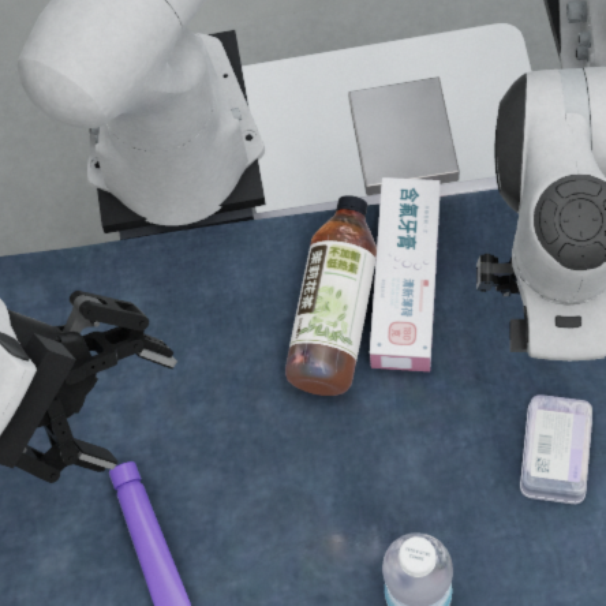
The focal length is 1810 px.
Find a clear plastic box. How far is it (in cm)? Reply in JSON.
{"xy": [567, 457], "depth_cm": 168.8}
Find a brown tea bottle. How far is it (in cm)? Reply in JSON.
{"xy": [336, 302], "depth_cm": 174.1}
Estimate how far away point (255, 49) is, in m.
2.80
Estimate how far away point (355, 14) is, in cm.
280.5
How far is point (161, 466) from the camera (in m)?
1.76
